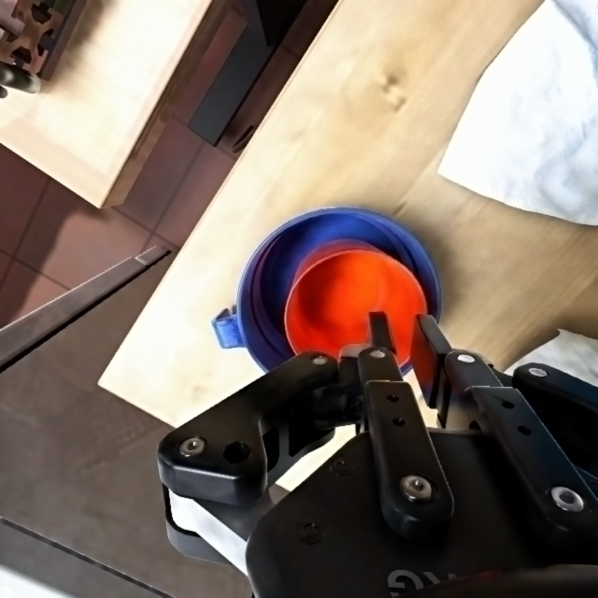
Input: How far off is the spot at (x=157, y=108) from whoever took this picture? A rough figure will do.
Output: 27 cm
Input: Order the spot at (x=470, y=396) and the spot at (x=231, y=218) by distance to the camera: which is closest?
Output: The spot at (x=470, y=396)
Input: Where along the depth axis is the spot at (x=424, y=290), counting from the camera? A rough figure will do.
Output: 22 cm
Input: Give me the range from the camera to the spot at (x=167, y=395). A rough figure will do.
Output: 28 cm
